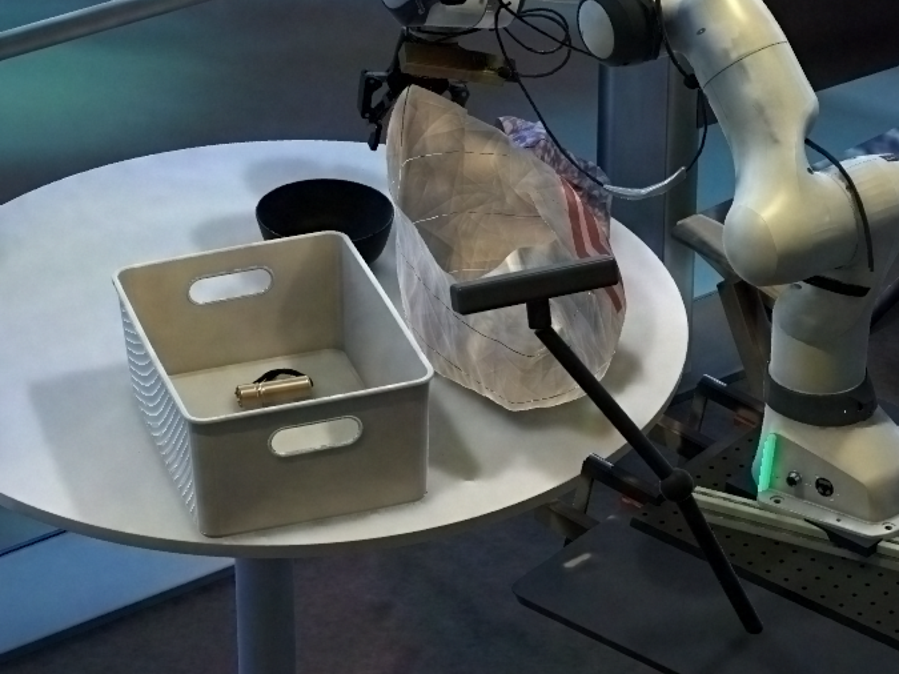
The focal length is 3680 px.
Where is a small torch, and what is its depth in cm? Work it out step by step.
Position in the image: (304, 388)
Endpoints: (234, 392), (310, 379)
Size in pixels = sqrt((310 - 234)^2 + (392 - 379)^2) = 77 px
Physical size: about 9.3 cm
Depth = focal length * physical size / size in pixels = 3680 * 9.3 / 77 = 444.5 cm
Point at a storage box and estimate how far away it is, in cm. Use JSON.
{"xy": [329, 437], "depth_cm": 437.3}
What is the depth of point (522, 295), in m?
3.73
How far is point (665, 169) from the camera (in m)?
5.72
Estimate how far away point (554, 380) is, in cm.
433.5
